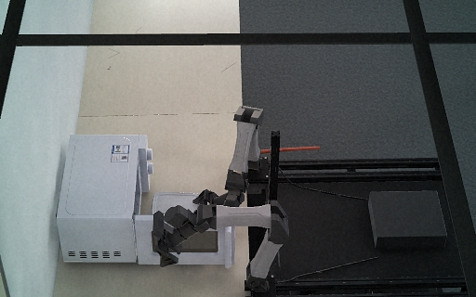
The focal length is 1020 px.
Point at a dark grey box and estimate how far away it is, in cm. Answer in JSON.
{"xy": [400, 214], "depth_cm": 383.6}
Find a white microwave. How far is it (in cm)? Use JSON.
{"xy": [100, 229], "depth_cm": 359.9}
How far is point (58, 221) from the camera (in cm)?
356.6
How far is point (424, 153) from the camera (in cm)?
524.4
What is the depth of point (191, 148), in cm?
418.3
